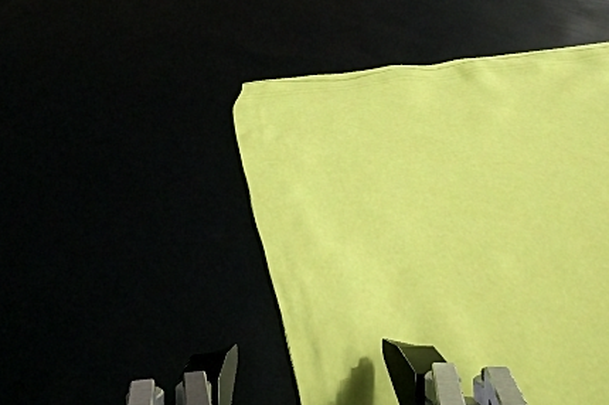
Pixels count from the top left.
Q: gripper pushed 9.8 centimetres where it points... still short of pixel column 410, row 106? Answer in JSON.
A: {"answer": true}
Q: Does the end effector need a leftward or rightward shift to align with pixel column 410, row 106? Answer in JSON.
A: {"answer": "right"}
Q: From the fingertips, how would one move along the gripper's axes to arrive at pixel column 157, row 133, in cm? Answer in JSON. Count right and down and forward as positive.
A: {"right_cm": -9.0, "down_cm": -9.5, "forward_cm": 12.9}
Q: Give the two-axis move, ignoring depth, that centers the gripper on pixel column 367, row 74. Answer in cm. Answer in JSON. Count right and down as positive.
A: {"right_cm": 4.7, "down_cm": -14.0}
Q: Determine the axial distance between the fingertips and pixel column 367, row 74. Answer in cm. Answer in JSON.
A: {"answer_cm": 16.7}
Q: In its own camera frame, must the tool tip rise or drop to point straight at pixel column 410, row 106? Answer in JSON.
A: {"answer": "up"}
